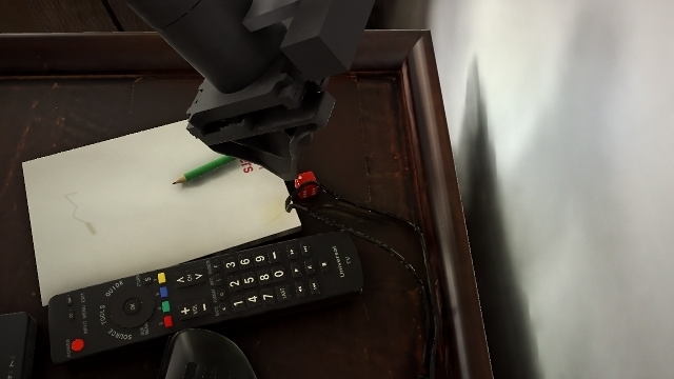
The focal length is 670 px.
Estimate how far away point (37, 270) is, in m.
0.487
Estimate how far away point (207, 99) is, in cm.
41.3
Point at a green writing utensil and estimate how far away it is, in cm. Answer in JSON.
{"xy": [197, 173], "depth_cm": 51.8}
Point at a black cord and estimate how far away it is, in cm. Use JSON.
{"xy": [298, 206], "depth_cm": 43.2}
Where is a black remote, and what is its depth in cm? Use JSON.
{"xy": [265, 280], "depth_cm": 46.6}
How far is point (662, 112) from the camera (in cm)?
31.0
